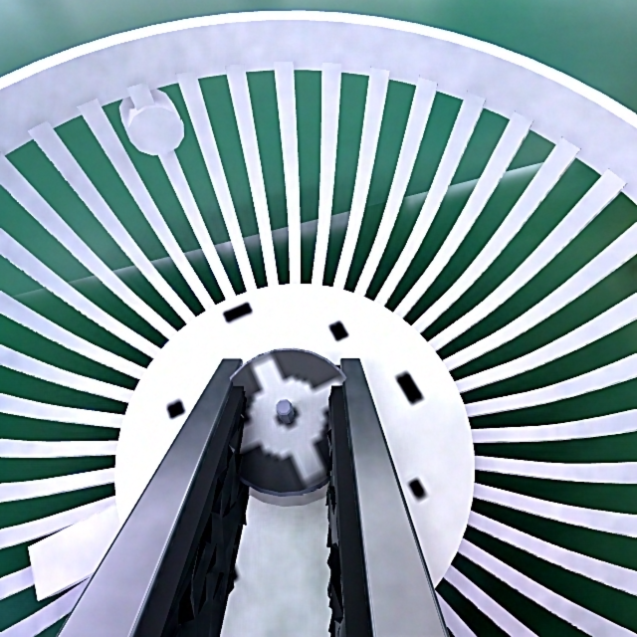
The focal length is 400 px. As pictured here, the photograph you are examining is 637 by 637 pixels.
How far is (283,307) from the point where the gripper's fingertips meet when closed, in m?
0.037

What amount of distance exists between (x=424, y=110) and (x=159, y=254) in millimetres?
109

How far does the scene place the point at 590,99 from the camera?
0.238 feet

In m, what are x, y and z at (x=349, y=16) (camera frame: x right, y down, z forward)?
(0.006, -0.062, 0.082)

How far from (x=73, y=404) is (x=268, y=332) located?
0.072 m

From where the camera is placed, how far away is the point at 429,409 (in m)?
0.102

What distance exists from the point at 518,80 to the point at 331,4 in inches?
7.59

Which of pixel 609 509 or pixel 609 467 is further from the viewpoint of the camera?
pixel 609 509

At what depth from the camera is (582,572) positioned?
8.6 centimetres

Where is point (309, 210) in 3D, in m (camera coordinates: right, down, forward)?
(-0.004, -0.044, 0.164)

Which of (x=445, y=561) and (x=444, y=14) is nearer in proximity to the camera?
(x=445, y=561)

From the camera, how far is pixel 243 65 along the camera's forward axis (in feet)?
0.290

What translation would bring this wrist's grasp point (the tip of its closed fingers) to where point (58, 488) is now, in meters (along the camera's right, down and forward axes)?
(-0.057, 0.021, 0.012)

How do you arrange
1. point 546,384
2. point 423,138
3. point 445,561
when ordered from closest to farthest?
point 445,561
point 546,384
point 423,138

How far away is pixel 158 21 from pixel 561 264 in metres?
0.232

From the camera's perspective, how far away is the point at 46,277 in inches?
3.96

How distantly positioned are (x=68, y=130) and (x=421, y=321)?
17.9 cm

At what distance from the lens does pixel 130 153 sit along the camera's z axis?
0.577ft

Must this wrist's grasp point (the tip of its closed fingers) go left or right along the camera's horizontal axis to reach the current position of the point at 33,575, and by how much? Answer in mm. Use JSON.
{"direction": "left", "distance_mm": 57}

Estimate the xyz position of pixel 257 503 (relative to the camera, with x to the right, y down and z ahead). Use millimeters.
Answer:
(-14, 43, 93)

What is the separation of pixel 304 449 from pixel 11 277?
0.145 meters

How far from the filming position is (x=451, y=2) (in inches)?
8.75

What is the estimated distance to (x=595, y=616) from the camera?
0.080 m

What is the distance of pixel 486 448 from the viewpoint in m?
0.125

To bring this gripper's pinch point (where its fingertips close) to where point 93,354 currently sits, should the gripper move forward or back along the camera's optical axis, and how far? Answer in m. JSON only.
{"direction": "forward", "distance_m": 0.026}

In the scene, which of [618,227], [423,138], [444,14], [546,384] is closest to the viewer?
[546,384]

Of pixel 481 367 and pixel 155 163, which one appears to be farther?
pixel 155 163
